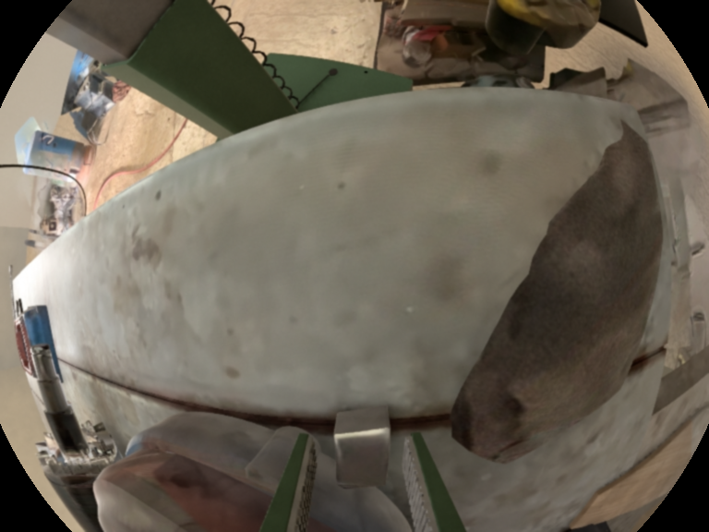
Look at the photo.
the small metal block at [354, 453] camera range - 4.5 inches.
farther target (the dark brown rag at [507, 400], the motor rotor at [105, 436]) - The motor rotor.
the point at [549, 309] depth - 4.2 inches.
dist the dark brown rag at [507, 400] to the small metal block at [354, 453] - 3.2 inches.
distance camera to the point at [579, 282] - 4.0 inches.
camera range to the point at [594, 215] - 4.0 inches.
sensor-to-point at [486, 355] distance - 4.7 inches.
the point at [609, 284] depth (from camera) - 3.8 inches.
